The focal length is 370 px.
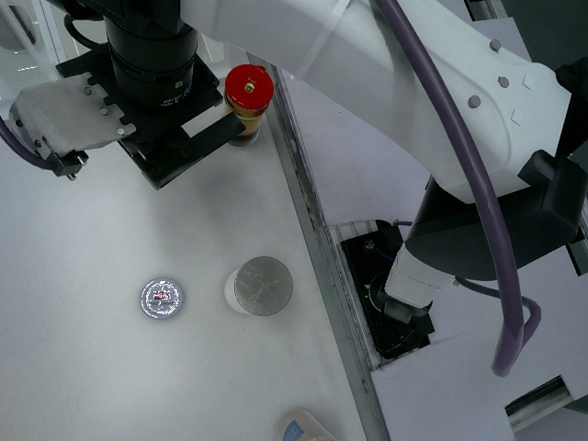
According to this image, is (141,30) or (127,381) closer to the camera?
(141,30)

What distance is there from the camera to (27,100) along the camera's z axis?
258 mm

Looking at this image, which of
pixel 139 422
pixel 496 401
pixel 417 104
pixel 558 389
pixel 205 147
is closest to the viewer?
pixel 417 104

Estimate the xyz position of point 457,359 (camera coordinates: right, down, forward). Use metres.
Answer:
(0.283, 0.240, 0.640)

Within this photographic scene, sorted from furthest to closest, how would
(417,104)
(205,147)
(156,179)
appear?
(205,147), (156,179), (417,104)

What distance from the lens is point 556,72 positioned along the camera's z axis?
0.179 meters

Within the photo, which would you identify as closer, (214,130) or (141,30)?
(141,30)

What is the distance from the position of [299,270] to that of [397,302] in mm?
178

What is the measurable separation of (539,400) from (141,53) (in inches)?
32.24

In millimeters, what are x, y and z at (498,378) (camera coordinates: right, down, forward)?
(358, 278, 652)

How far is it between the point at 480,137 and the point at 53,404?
1.912 feet

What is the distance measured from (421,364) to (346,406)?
0.479ft

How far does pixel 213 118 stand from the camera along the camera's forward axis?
625mm

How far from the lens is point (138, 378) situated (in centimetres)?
51.4

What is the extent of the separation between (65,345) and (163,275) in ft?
0.512

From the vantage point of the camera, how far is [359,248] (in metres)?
0.612

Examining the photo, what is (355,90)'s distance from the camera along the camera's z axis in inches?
6.98

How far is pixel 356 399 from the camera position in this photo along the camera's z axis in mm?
598

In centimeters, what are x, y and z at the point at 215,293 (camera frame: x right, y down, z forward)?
(-12.1, 11.2, 56.5)

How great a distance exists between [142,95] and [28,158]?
3.52 inches

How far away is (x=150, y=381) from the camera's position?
51.7 centimetres

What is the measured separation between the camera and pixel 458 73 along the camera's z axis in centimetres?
16.0

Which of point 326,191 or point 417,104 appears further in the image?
point 326,191
